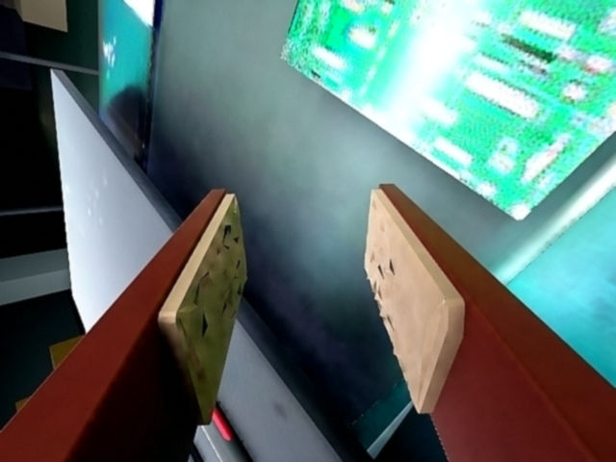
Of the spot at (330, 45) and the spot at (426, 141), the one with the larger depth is the spot at (330, 45).
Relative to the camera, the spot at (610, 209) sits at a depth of 102 mm.
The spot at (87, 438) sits 22 mm from the camera.
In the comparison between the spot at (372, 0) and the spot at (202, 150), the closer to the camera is the spot at (372, 0).
